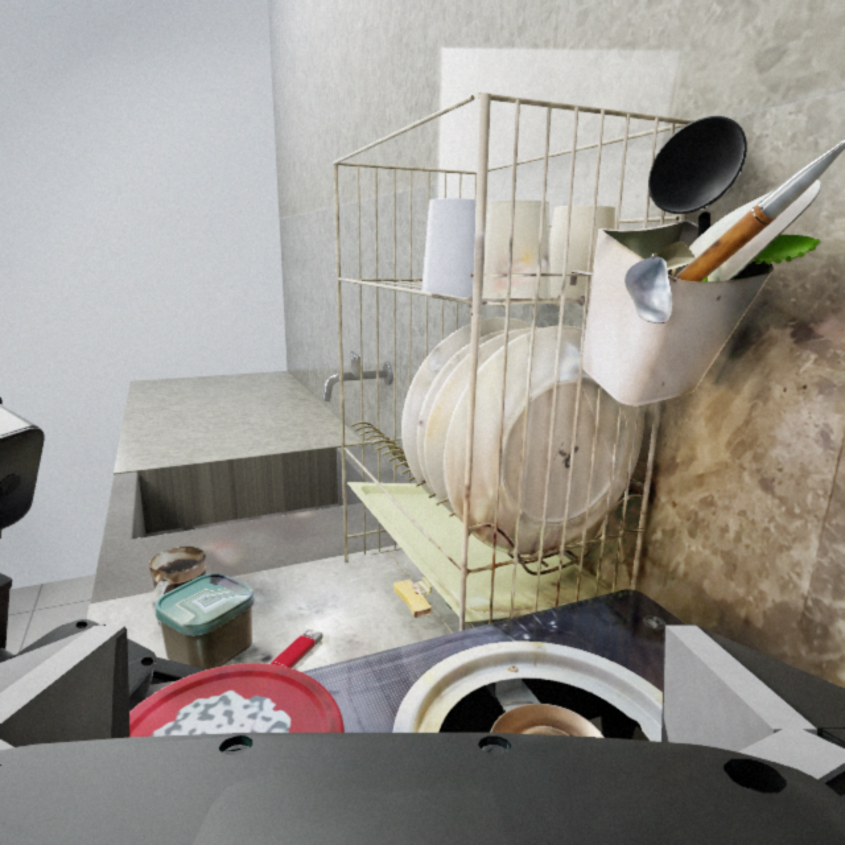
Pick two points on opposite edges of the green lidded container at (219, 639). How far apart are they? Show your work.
Real span ≈ 10.2 cm
Edges: (165, 648), (251, 635)
Apparent span = √((251 − 165)² + (648 − 635)²) = 87 px
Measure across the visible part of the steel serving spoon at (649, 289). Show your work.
Real span ≈ 2.7 cm
Edges: (628, 293), (669, 286)
Apparent span = √((669 − 628)² + (293 − 286)²) = 42 px
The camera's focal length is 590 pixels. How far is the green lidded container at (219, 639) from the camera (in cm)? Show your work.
Distance from the camera = focal length × real span ÷ apparent span = 590 × 10.2 ÷ 87 = 69.2 cm
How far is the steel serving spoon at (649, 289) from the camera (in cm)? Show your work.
Distance from the camera = focal length × real span ÷ apparent span = 590 × 2.7 ÷ 42 = 37.9 cm
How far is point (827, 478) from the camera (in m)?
0.46
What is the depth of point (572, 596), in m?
0.69
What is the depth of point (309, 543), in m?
1.03
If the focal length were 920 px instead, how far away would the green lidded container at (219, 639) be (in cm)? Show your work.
Distance from the camera = focal length × real span ÷ apparent span = 920 × 10.2 ÷ 87 = 107.9 cm
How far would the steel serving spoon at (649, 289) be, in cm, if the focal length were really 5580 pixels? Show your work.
Distance from the camera = focal length × real span ÷ apparent span = 5580 × 2.7 ÷ 42 = 358.7 cm
